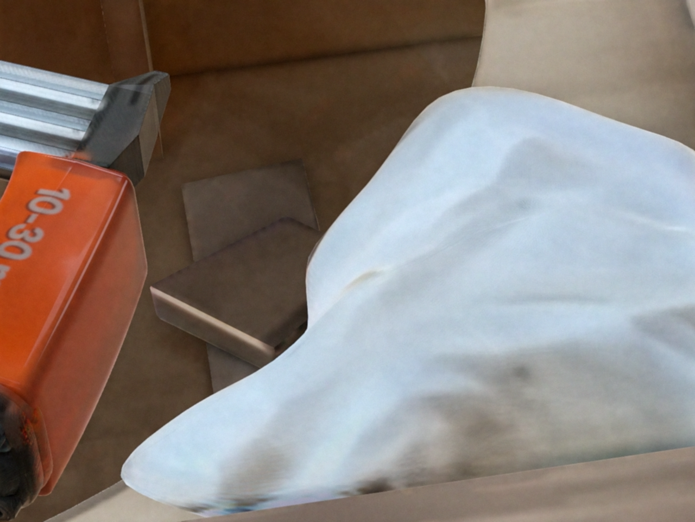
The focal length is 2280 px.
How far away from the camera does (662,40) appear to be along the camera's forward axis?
60.6cm

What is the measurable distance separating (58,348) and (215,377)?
0.748 feet

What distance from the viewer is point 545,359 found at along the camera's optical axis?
46.2 centimetres

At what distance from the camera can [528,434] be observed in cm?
46.0

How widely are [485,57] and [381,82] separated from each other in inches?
16.50

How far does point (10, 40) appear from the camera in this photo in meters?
1.005

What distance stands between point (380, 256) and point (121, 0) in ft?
1.521

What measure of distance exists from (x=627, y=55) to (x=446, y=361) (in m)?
0.175

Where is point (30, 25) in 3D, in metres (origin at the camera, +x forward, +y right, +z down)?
(1.000, -0.139, -0.103)

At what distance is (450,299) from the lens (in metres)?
0.466

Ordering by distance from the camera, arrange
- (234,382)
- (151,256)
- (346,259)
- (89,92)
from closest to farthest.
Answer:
1. (346,259)
2. (89,92)
3. (234,382)
4. (151,256)

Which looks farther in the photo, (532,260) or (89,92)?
(89,92)

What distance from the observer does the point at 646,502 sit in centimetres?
44.6

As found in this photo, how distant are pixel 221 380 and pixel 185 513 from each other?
1.234ft

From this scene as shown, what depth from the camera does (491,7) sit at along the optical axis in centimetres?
61.8

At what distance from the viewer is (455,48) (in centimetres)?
103.5

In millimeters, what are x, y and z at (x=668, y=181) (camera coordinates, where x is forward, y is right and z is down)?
(518, 73, -18)

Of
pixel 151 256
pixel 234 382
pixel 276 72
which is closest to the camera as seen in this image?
pixel 234 382

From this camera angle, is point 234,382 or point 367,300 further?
point 234,382

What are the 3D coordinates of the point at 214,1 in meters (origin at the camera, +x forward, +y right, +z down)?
(1.004, -0.058, -0.114)

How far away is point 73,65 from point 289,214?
0.140m

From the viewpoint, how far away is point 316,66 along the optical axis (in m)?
1.032

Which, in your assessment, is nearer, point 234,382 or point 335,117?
point 234,382
